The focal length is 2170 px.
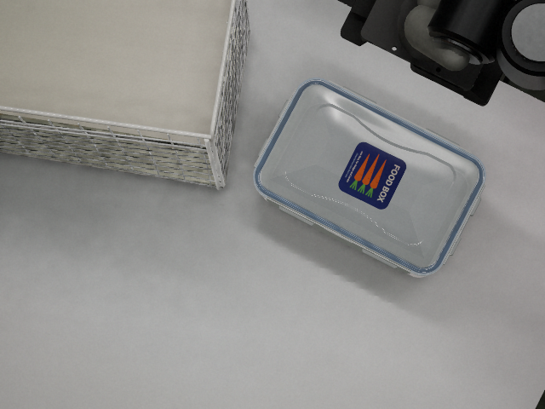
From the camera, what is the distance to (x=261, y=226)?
2.056 meters

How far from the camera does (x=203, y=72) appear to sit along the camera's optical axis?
1.878m

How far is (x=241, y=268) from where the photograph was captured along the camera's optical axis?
80.71 inches

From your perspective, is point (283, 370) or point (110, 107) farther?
point (283, 370)

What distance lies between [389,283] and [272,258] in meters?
0.113

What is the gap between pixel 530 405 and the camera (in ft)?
6.644

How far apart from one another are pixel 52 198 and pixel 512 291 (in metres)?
0.445

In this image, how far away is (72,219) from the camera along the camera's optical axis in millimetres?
2060

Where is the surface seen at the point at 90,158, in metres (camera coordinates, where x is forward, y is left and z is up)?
(2.055, 0.172, 0.044)

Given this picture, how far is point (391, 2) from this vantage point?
177.5 cm

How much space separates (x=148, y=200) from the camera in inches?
81.17

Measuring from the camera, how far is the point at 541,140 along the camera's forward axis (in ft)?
6.770

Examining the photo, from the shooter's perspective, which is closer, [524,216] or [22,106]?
[22,106]

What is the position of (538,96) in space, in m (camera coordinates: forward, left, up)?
(2.700, -0.332, 0.134)

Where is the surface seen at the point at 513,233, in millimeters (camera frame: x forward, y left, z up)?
(2050, -228, -28)

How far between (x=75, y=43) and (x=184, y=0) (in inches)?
4.01

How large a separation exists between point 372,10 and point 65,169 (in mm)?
424

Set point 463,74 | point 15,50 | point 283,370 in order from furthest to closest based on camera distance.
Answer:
1. point 283,370
2. point 15,50
3. point 463,74

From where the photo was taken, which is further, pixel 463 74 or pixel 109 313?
pixel 109 313

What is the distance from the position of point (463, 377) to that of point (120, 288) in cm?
33.4

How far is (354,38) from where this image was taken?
1801 mm

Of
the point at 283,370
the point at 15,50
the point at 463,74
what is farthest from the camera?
the point at 283,370

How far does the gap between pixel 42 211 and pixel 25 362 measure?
5.67 inches
